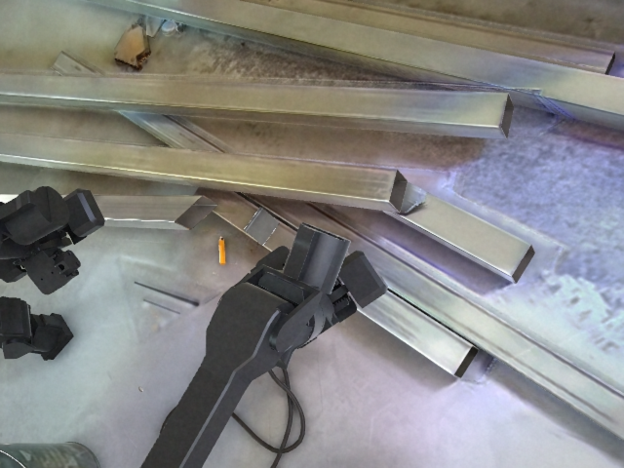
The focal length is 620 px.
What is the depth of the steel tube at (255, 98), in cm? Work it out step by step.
Physical span ≈ 6.4 cm
Edges: (254, 120), (257, 83)
Apparent span = √((257 - 254)² + (120 - 83)²) = 37 px
Distance from the camera = focal length × physical span / apparent span = 620 × 6.4 / 37 = 107.2 cm
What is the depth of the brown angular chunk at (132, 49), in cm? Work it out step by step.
Physical span ≈ 8.2 cm
Edges: (125, 63), (144, 30)
Apparent span = √((144 - 125)² + (63 - 30)²) = 38 px
Distance from the camera = focal length × physical span / apparent span = 620 × 8.2 / 38 = 133.8 cm
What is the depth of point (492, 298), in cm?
85.9
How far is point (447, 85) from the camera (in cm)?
96.9
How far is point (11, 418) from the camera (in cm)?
116.5
